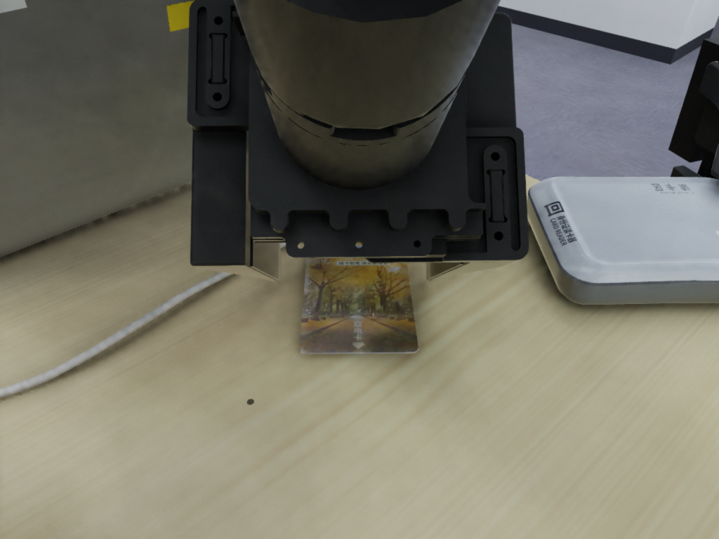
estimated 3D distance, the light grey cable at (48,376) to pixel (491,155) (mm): 203
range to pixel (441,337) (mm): 261
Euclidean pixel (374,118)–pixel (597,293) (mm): 183
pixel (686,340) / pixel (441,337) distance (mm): 115
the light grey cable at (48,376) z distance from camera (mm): 236
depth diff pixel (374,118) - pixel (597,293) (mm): -140
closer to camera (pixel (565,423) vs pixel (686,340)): pixel (565,423)
